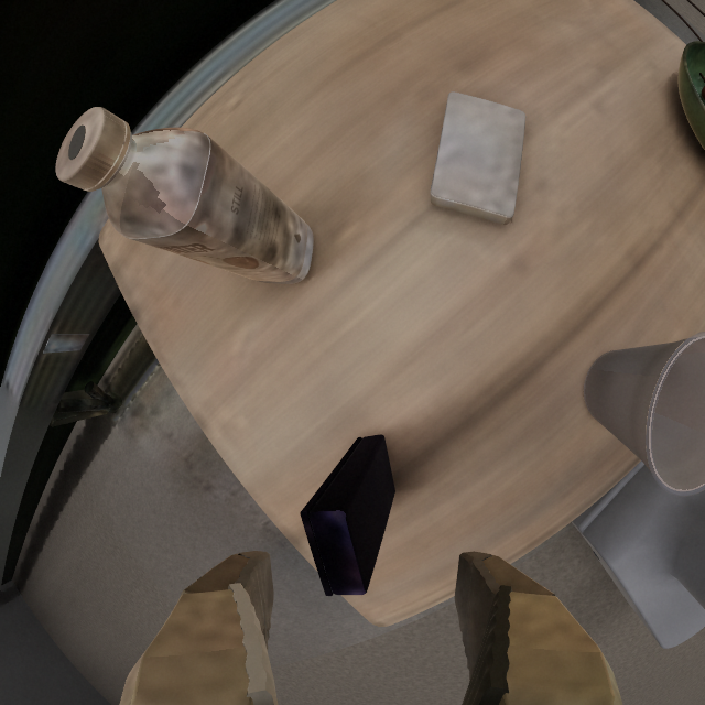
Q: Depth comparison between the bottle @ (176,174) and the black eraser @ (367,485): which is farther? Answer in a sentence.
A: Measured from the camera, the farther of the bottle @ (176,174) and the black eraser @ (367,485) is the black eraser.
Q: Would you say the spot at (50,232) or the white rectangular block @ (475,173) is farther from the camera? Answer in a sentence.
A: In terms of distance to the camera, between the spot at (50,232) and the white rectangular block @ (475,173) the larger belongs to the spot at (50,232).
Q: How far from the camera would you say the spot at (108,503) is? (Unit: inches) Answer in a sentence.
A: From where the picture was taken, the spot at (108,503) is about 38.8 inches away.
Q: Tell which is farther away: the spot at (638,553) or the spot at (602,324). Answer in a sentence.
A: Of the spot at (638,553) and the spot at (602,324), the more distant from the viewpoint is the spot at (638,553).
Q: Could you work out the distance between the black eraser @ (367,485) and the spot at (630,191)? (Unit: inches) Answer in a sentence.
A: The spot at (630,191) lies at a distance from the black eraser @ (367,485) of about 13.3 inches.
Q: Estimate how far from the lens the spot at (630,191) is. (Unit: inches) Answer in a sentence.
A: Seen from the camera, the spot at (630,191) lies at a depth of 8.8 inches.
